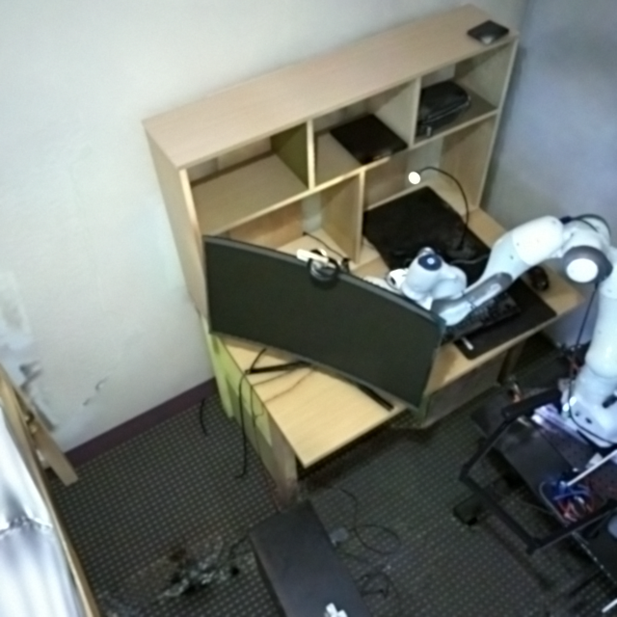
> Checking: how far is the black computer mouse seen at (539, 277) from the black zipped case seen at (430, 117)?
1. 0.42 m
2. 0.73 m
2. 0.73 m
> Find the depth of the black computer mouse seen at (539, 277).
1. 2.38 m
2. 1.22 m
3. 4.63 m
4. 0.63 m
1. 2.38 m
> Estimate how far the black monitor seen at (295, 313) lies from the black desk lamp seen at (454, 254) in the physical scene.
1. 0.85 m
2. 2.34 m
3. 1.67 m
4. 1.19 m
1. 0.85 m
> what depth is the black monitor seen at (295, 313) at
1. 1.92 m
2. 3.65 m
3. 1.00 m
1. 1.92 m
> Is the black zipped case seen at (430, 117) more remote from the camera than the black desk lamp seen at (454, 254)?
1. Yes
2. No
2. No
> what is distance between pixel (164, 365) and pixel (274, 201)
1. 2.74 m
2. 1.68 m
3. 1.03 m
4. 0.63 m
3. 1.03 m
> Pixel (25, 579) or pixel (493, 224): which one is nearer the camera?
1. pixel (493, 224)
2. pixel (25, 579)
2. pixel (25, 579)
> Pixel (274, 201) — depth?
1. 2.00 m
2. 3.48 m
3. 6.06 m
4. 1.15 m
1. 2.00 m
